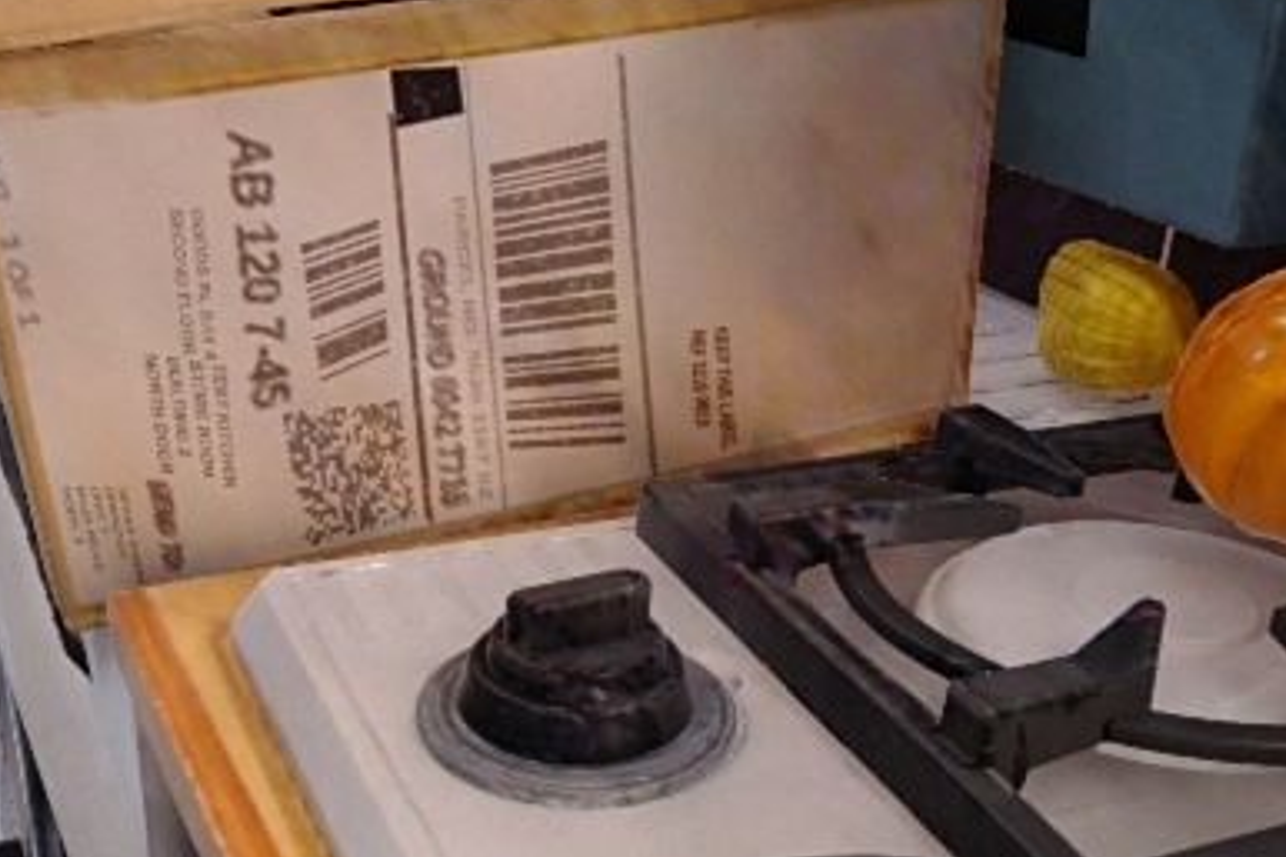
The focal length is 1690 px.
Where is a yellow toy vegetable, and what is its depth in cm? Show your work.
Location: (1107, 328)
Edges: (1088, 389), (1138, 256)
Apparent size = sqrt((1138 - 1088)^2 + (389 - 256)^2) = 142 px
Real size ≈ 3.4 cm
Depth = focal length * real size / apparent size = 1690 * 3.4 / 142 = 40.5 cm
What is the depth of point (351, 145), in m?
0.309
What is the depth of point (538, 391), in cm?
34.9
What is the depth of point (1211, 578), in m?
0.296
